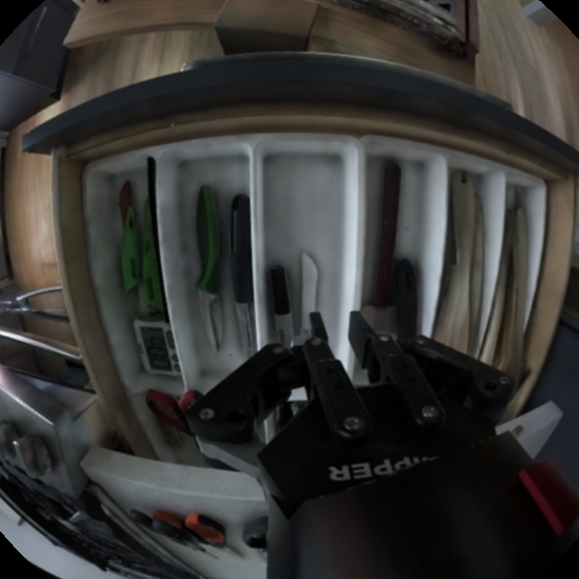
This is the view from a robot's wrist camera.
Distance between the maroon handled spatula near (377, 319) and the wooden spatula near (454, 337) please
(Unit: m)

About 0.103 m.

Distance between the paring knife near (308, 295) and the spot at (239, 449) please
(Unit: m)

About 0.220 m.

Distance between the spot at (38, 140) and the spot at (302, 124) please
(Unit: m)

About 0.244 m.

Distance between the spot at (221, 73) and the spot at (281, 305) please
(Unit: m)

About 0.222 m.

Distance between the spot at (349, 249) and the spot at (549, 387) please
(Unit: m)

About 0.420 m.

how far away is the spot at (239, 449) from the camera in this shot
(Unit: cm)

Roughly 7.2 cm.

